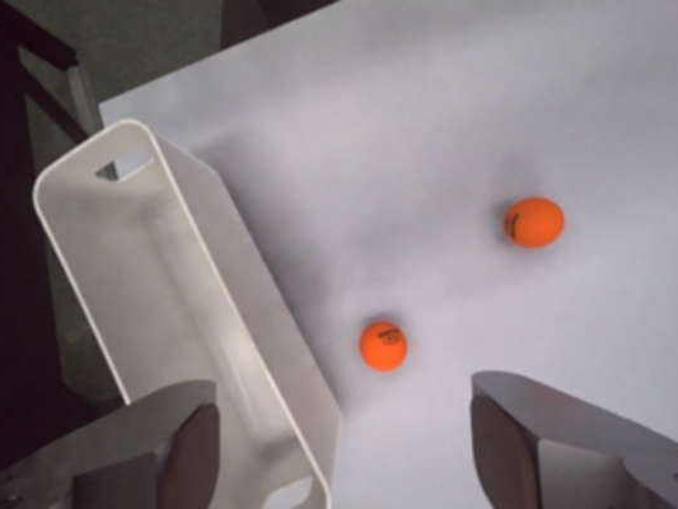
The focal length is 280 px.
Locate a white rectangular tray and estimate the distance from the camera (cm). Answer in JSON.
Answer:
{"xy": [197, 313], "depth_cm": 26.4}

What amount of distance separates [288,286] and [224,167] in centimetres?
13.3

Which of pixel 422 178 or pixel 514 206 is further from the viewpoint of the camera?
pixel 422 178

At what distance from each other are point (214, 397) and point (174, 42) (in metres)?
1.381

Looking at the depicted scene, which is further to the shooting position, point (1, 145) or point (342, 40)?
point (1, 145)

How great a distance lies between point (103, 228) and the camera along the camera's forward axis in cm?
22.3

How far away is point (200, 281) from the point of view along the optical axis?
267mm

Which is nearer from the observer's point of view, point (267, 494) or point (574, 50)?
point (267, 494)

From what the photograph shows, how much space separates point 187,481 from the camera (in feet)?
0.237

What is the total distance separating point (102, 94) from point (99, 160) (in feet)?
4.170

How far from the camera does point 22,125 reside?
978 millimetres

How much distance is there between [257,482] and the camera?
0.223 meters

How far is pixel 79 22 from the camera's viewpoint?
109.2 cm

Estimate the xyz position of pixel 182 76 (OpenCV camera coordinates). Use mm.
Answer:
(-157, -178, 280)

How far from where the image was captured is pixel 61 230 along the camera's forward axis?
0.632ft

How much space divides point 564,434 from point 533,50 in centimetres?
30.1

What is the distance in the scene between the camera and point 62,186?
200 mm

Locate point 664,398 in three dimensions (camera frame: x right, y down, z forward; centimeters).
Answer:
(26.3, 11.7, 22.1)
